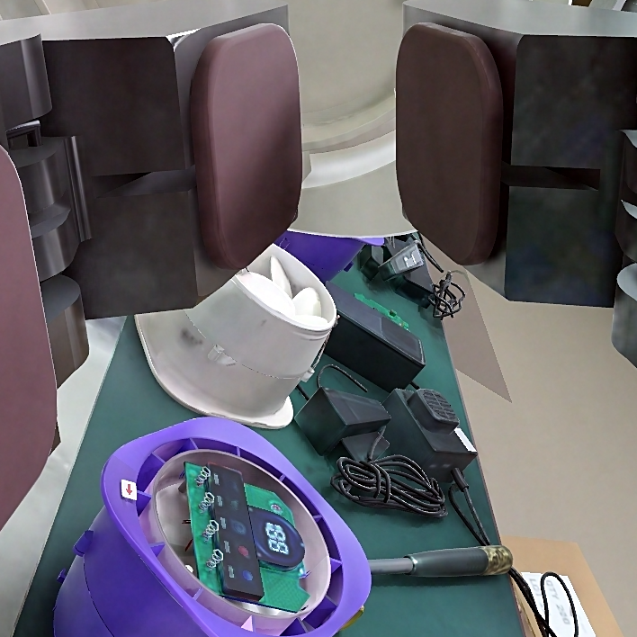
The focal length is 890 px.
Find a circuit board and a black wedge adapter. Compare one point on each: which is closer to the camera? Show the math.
Circuit board: pixel (228, 545), depth ≈ 43.9 cm
Black wedge adapter: pixel (336, 425), depth ≈ 74.0 cm
Depths: 43.9 < 74.0
Answer: circuit board
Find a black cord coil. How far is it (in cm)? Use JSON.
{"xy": [411, 491], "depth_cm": 76.7}
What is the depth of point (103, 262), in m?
0.106
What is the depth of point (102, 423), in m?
0.605
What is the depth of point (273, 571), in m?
0.452
